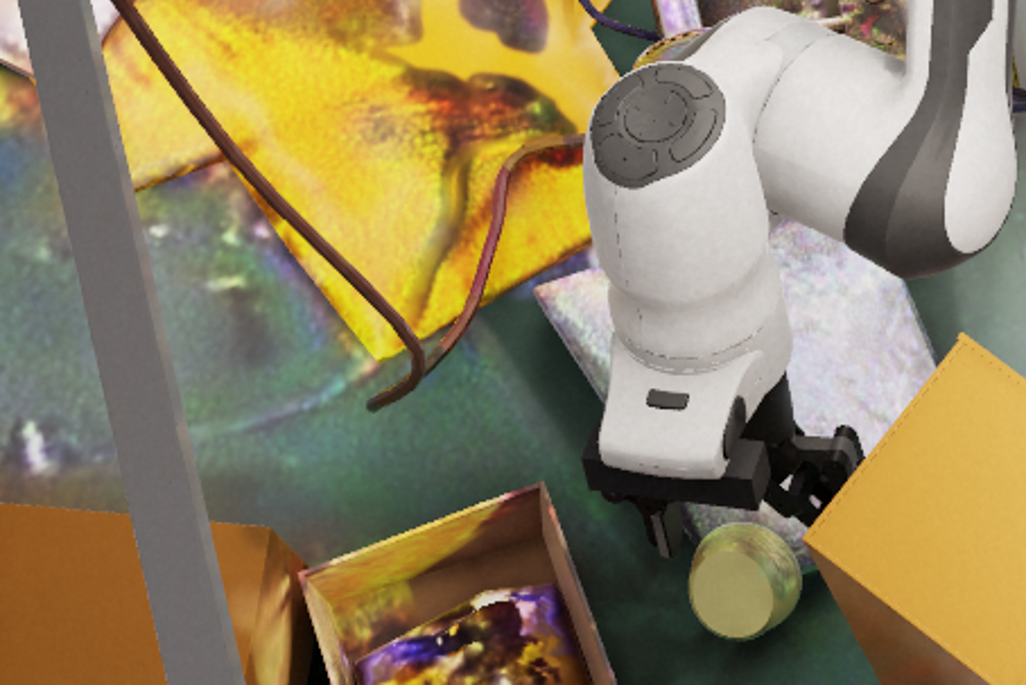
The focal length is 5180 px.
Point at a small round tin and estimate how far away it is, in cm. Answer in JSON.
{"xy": [751, 561], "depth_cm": 274.7}
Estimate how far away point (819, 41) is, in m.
2.588
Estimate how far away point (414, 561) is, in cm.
281.0
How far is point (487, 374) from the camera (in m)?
2.871
